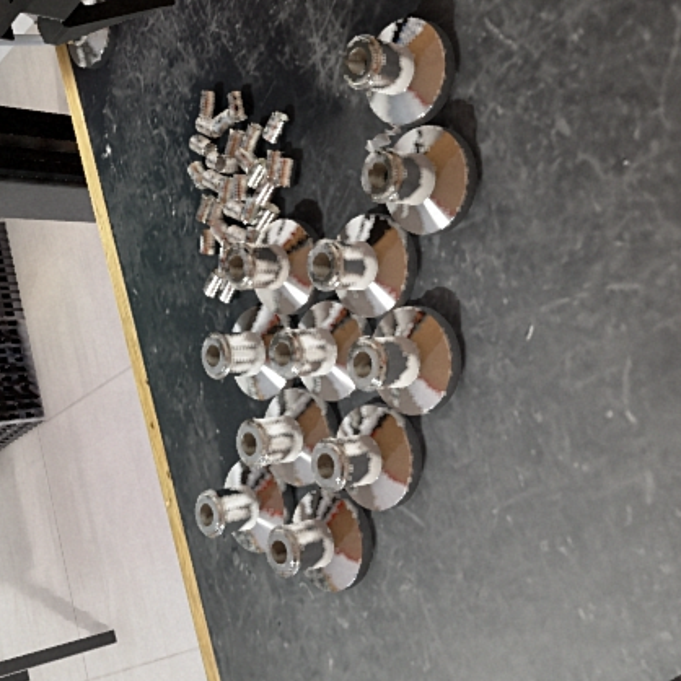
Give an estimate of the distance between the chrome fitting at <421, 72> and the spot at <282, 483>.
25.1 centimetres
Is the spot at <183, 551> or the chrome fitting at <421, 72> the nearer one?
The chrome fitting at <421, 72>
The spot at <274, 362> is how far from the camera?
54.8 centimetres
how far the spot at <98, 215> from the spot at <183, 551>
25.1 centimetres
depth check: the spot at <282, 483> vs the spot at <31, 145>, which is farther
The spot at <31, 145>
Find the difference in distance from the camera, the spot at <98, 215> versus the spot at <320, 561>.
19.1 centimetres
